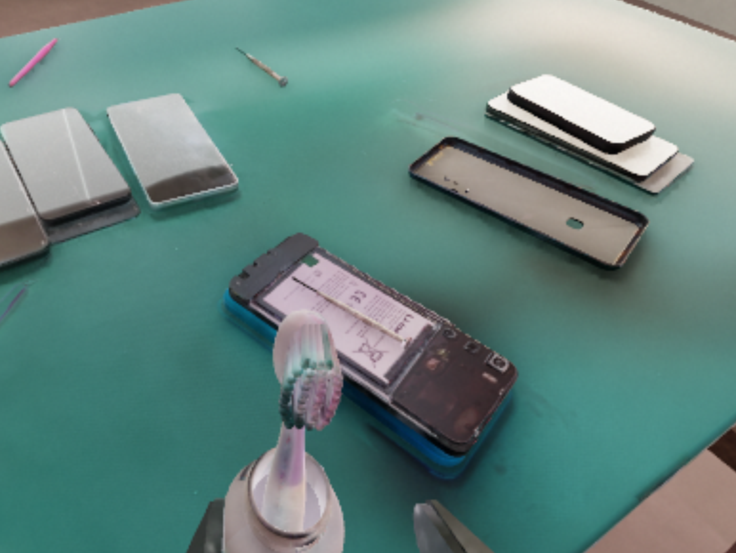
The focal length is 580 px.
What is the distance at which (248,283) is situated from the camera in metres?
0.36

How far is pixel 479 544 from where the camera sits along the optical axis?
98 millimetres

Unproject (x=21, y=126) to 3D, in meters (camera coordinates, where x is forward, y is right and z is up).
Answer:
(0.458, -0.313, 0.137)

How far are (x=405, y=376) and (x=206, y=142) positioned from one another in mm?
276

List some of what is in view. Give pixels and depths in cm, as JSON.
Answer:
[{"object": "open black phone", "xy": [435, 391], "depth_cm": 33.6}, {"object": "black back cover", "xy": [521, 204], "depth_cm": 50.1}]

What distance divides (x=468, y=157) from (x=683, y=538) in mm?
987

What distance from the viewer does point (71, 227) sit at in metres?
0.40

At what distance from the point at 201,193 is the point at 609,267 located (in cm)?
29.9

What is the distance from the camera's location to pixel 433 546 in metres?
0.10

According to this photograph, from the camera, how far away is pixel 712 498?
1289 mm

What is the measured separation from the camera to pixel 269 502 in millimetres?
188

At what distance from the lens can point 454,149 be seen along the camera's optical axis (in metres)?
0.55

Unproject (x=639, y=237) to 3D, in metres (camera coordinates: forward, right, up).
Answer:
(0.481, 0.189, 0.033)

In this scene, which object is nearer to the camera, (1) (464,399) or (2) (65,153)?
(1) (464,399)

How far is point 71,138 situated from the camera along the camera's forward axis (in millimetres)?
457

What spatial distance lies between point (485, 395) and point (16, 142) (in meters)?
0.42

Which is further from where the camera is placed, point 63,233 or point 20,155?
point 20,155

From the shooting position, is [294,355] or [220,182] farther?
[220,182]
